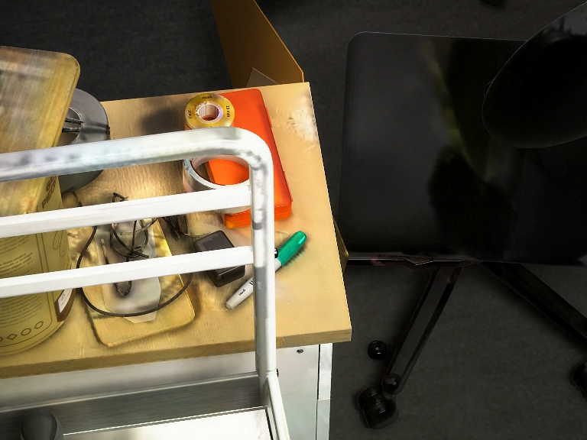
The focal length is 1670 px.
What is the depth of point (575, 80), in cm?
229.1
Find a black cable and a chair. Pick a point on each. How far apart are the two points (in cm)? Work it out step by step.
Black cable: at (116, 236), depth ≈ 202.3 cm
Chair: at (449, 176), depth ≈ 270.6 cm
Offset across the image ≈ 47.8 cm
Depth offset = 270.6 - 202.3 = 68.3 cm
Straight-line distance = √(offset across the image² + depth offset²) = √(47.8² + 68.3²) = 83.4 cm
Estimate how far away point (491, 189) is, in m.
2.691
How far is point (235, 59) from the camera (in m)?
3.124
